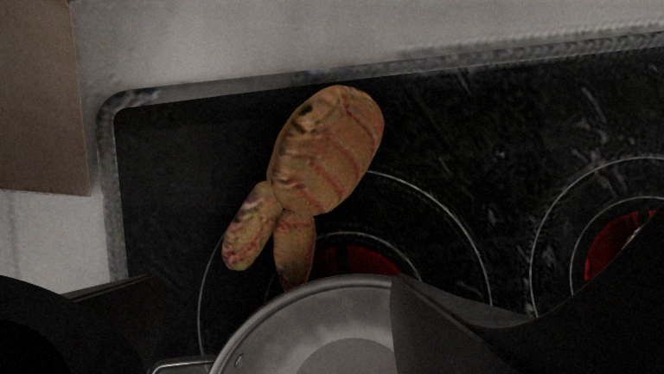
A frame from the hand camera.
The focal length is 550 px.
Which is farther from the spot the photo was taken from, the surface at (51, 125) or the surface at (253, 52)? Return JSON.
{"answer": "surface at (253, 52)"}
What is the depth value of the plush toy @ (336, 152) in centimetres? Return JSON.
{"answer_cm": 18.4}
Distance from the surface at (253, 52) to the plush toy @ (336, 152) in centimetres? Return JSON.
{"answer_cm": 5.6}
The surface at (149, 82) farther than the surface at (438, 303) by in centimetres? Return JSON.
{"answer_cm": 11.8}
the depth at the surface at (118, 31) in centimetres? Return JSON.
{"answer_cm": 20.7}
